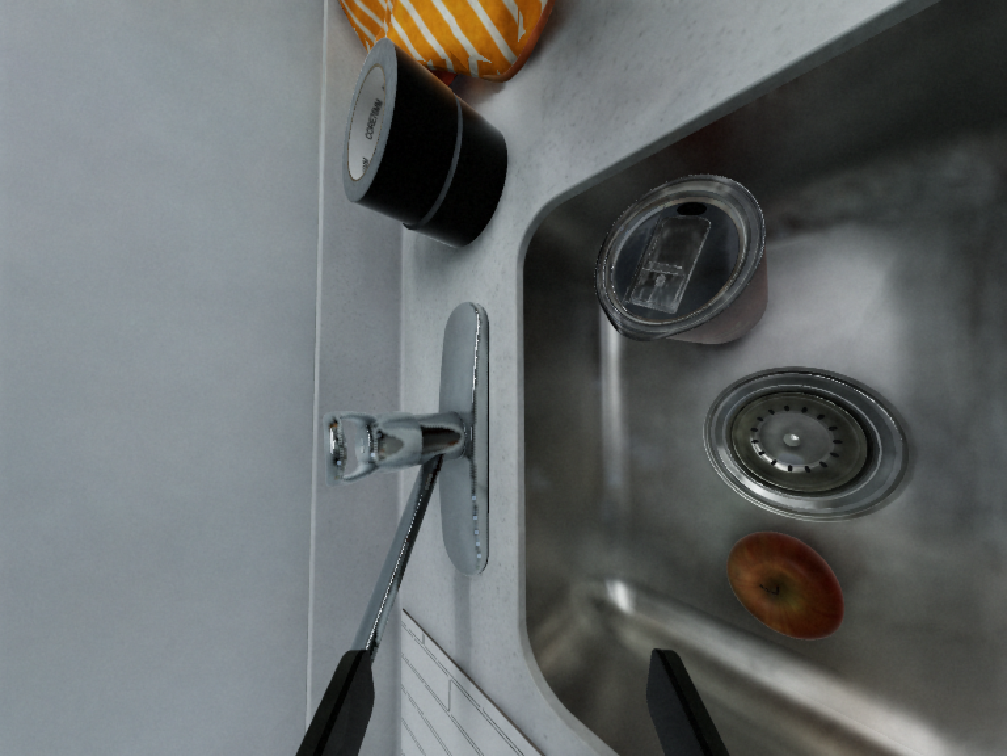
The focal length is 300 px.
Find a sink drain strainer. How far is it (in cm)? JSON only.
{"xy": [801, 457], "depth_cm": 25.7}
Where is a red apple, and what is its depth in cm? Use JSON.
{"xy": [788, 584], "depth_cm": 20.4}
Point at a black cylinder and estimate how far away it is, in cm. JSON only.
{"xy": [453, 214], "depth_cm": 26.2}
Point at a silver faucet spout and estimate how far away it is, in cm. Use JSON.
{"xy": [441, 427], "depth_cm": 25.3}
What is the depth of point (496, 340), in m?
0.272
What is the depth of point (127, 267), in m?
0.251
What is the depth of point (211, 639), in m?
0.277
